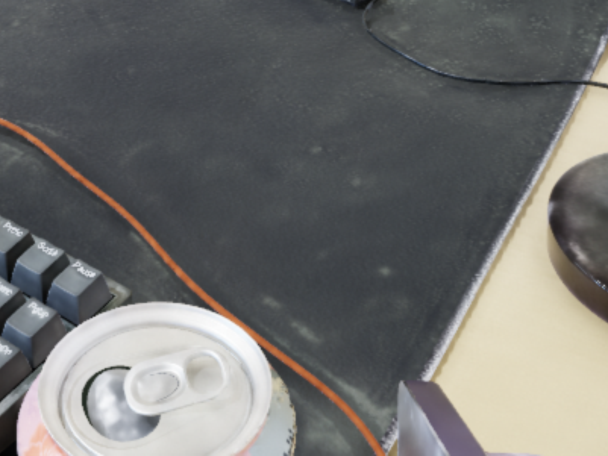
Give the vertical distance between the gripper's pointing direction and the red mouse cable at [378, 447] in the hand-mounted camera view.
Down: 2.8 inches
Give the vertical distance between the gripper's pointing direction and point [237, 40] in the hand-mounted camera view.
Up: 2.8 inches
Give the vertical distance between the gripper's pointing direction and point [602, 181] in the hand-mounted camera view.
Up: 0.3 inches
teleop check: sideways distance from claw to the red mouse cable at [378, 447]?
Right: 2.9 inches
State the lateral offset of point [602, 181] with respect to the gripper tips.
Right: 7.6 inches
